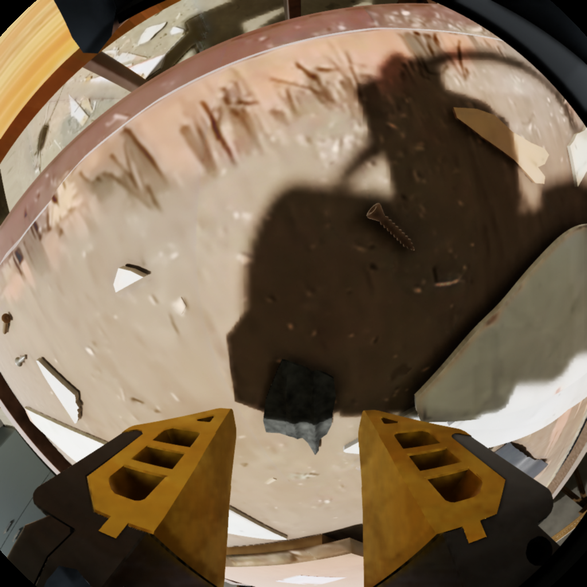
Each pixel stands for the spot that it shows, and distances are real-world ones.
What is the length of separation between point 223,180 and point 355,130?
46mm

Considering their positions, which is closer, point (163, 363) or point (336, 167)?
point (336, 167)

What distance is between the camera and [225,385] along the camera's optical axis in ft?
0.348

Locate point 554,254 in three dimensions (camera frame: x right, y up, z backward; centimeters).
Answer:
(11.1, 1.6, -7.5)

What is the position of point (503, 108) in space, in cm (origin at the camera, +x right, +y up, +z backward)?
(8.2, 7.3, -6.4)

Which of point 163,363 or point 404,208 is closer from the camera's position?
point 404,208

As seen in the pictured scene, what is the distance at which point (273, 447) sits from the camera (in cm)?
11.9

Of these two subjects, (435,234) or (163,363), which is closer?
(435,234)

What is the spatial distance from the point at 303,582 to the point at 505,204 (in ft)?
1.241

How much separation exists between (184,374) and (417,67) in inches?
5.94

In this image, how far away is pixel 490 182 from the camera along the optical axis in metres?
0.076

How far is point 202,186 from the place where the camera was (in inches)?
3.17

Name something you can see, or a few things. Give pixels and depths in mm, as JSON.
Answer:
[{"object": "screw", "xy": [398, 234], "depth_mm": 80}, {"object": "wood scrap", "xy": [499, 136], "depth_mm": 67}, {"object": "white chip", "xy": [130, 276], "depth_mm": 87}, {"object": "small white scrap", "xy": [72, 400], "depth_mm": 113}]

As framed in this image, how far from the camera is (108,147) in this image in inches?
2.94

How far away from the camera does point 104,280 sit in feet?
0.303

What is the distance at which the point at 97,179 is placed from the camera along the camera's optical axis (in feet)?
0.258

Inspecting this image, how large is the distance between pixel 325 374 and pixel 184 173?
8.9cm

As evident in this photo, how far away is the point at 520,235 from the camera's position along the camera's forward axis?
81mm
